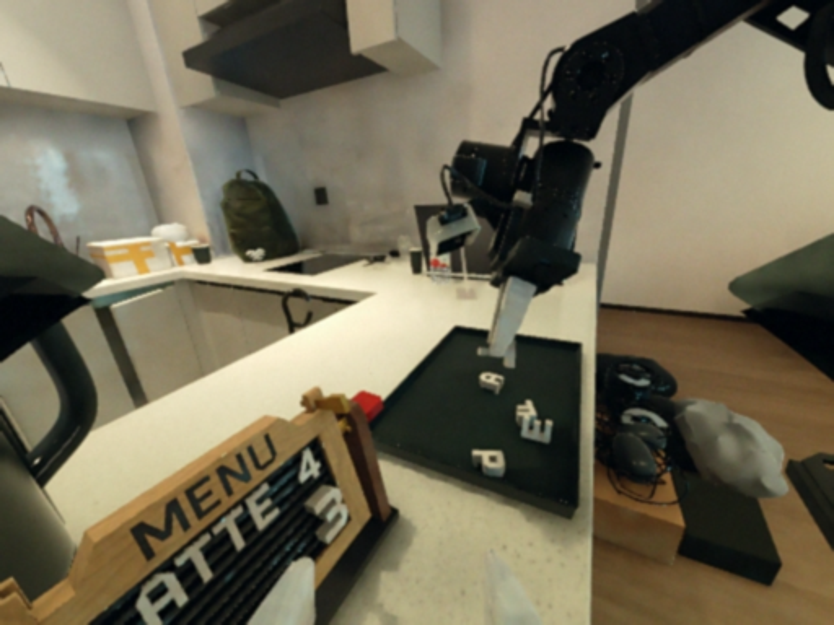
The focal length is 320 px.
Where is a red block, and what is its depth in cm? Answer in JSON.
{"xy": [364, 399], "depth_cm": 27.7}
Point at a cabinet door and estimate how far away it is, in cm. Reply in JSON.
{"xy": [149, 344], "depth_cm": 137.9}
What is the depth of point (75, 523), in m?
0.300
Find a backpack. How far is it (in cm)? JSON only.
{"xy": [269, 238], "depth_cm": 158.9}
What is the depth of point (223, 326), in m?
1.541
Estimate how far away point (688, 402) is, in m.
1.345
